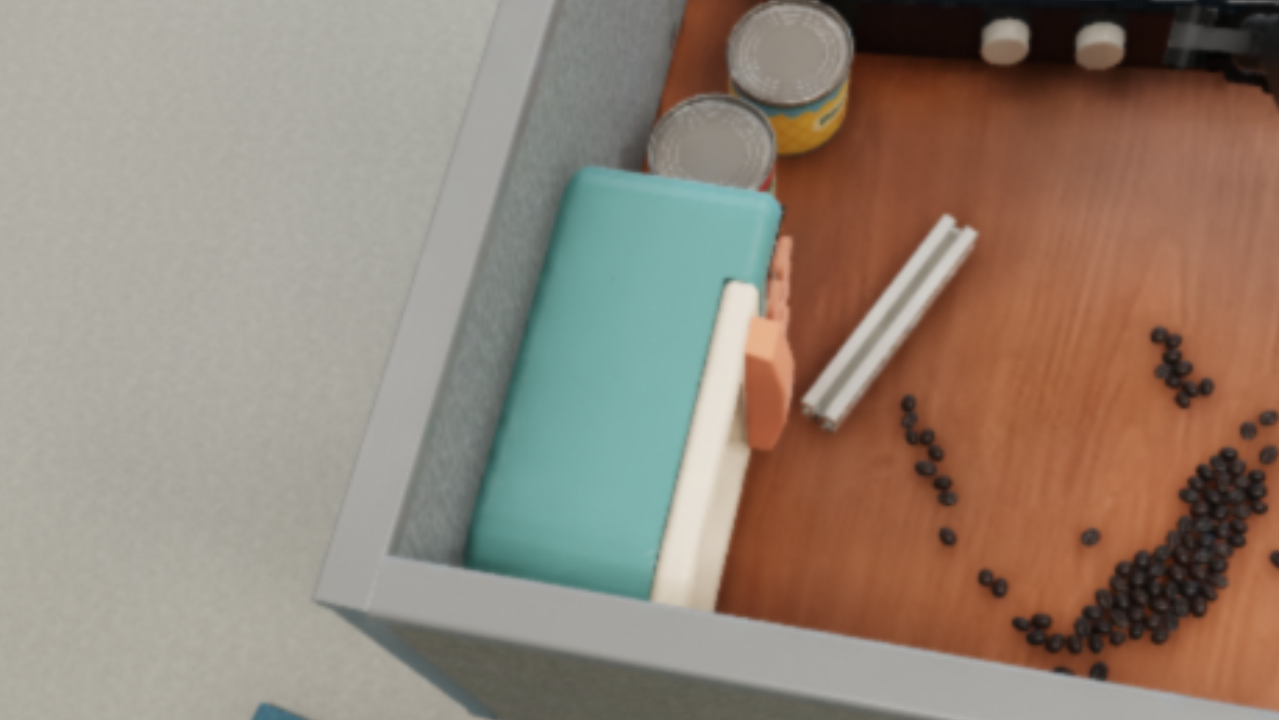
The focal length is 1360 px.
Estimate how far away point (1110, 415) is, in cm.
71.5
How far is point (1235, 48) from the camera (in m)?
0.57
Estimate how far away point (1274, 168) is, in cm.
74.3
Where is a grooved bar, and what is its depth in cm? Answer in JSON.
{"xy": [829, 410], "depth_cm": 71.7}
